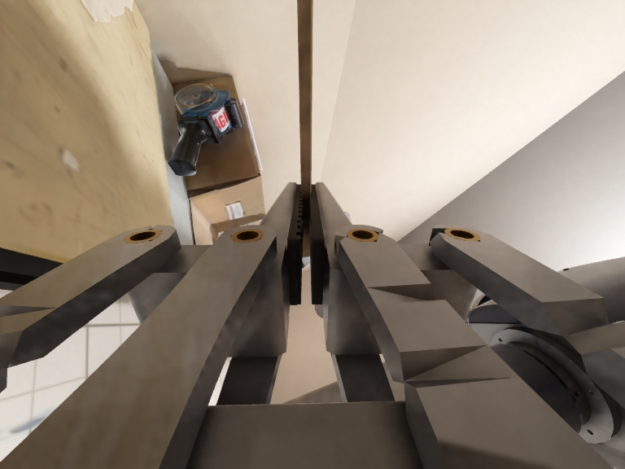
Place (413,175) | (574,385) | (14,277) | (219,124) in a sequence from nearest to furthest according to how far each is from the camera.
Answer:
(14,277), (574,385), (219,124), (413,175)

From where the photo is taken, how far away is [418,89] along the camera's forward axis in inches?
35.49

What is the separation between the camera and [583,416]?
23.6cm

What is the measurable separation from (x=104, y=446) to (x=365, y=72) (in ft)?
3.137

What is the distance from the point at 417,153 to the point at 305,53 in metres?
1.515

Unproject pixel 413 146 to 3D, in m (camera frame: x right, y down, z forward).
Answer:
(0.584, -0.504, 1.285)

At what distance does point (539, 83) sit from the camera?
3.649 ft

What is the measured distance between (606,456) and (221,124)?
758 mm

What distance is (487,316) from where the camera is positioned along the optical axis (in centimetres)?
34.9

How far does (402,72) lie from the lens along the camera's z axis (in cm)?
80.8

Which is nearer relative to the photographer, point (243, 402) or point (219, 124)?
point (243, 402)

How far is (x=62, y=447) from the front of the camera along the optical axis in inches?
0.55

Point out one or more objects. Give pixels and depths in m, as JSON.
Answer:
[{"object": "tape gun", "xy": [197, 129], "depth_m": 0.460}]

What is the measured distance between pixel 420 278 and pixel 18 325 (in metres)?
0.045

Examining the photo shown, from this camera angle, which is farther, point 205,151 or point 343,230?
point 205,151

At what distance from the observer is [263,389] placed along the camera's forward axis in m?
0.043

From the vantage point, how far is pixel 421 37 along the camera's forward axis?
70.9 cm

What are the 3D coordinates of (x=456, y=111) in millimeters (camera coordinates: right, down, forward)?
(712, -611, 1106)
